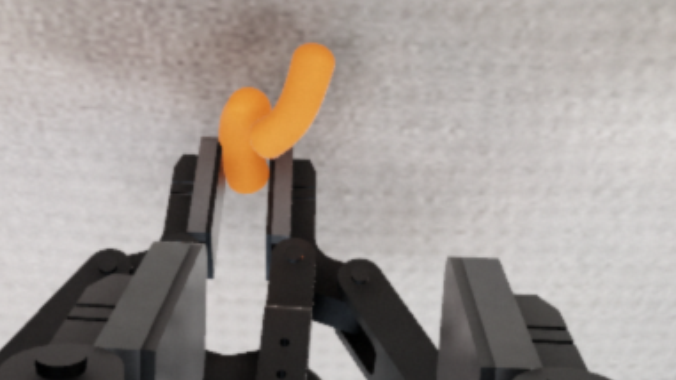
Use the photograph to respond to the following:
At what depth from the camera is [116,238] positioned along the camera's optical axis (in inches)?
16.17

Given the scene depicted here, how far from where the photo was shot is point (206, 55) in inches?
13.35

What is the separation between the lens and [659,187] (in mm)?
383

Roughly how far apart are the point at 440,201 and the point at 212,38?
0.104m

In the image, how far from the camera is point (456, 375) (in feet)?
0.460

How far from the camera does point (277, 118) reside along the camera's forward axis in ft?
1.031

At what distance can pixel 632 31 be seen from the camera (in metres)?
0.328

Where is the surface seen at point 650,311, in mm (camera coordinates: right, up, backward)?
(120, -46, -441)

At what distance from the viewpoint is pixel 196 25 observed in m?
0.330

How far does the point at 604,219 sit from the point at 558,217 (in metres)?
0.016

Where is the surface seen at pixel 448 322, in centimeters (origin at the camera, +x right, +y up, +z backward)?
(1.4, -1.7, -15.1)

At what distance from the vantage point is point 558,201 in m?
0.390

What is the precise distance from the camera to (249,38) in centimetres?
33.3

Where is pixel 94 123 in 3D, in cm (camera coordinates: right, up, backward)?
(-7.7, 2.1, -36.3)
